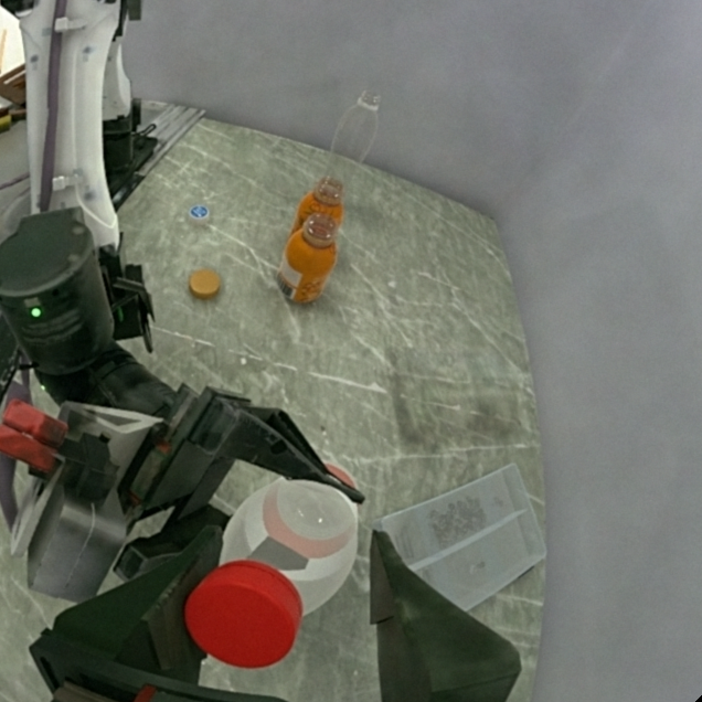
Input: What's the depth to point (64, 328)?
Output: 12.6 centimeters.
Input: Need the closer of the red bottle cap at (235, 627) and point (215, 375) to the camera.
Output: The red bottle cap at (235, 627).
Input: Need depth of point (202, 512) from the camera.
Output: 20.2 centimeters.
Input: What's the camera's distance to the translucent bottle at (315, 545)?
Output: 12.4 centimeters.
Input: At what distance from the camera does point (458, 280) appear?
Output: 61.2 centimeters.
